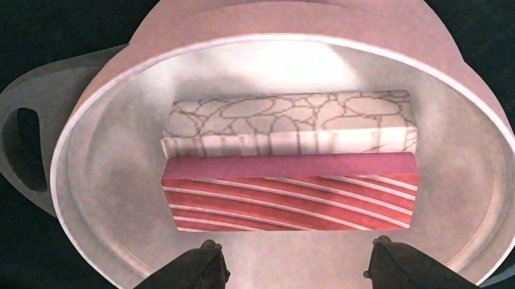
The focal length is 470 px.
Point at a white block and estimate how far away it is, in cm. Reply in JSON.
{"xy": [296, 123], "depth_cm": 14.0}
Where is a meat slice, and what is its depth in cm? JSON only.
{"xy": [333, 197], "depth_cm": 14.1}
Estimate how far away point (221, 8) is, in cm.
8.6
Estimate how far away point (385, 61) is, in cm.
14.2
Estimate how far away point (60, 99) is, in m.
0.102
